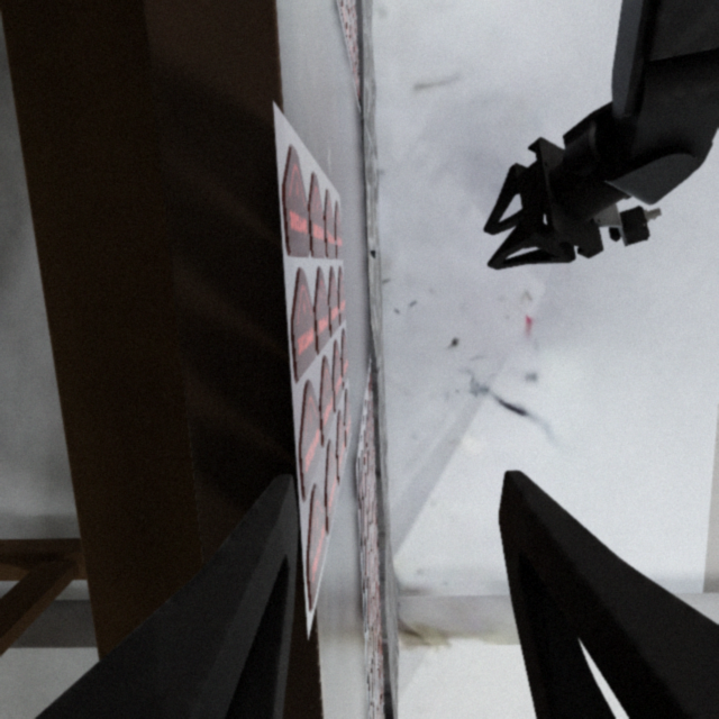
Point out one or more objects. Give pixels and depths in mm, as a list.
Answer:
- red sticker sheet (303, 240): 146 mm

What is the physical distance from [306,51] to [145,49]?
53 mm

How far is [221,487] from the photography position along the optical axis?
0.154 meters

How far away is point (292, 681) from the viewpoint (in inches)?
6.52

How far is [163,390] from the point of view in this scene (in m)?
0.204

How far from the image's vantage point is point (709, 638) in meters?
0.060

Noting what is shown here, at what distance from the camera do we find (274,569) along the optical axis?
0.291 feet

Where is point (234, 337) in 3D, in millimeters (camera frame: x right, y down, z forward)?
(-33, -6, 146)

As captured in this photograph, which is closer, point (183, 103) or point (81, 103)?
point (183, 103)

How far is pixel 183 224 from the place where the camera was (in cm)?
14.1

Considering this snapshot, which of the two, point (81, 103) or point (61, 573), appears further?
point (61, 573)

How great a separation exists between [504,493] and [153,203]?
0.151m

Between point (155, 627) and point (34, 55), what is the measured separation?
19.6 cm

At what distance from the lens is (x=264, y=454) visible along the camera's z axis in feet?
0.499

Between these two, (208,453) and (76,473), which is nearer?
(208,453)

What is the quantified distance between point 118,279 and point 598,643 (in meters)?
0.183

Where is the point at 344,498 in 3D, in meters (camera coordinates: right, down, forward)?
(-0.007, 0.066, 0.263)

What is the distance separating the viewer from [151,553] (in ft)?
0.712
